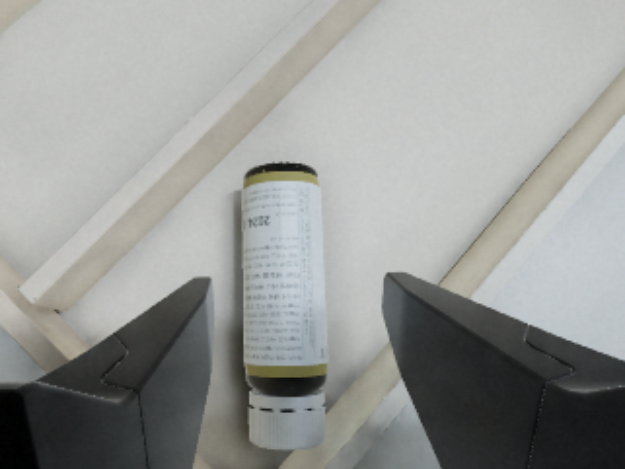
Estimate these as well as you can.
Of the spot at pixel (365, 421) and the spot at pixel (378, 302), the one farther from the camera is the spot at pixel (378, 302).
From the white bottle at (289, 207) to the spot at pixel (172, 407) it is 3.0 in.
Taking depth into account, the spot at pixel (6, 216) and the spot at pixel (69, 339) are 1.9 in apart.
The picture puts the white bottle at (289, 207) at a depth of 5.4 in.
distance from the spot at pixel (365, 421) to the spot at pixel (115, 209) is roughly 3.4 in
